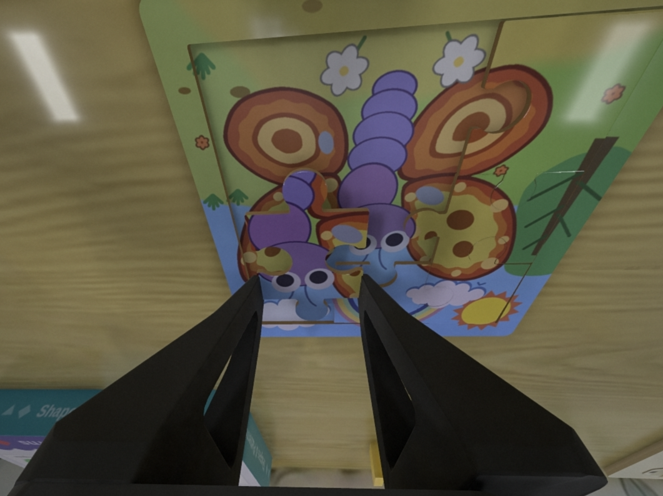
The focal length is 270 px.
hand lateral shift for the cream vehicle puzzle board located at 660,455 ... 31.8 centimetres to the right
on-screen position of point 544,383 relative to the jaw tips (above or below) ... below
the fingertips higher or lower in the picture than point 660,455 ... higher
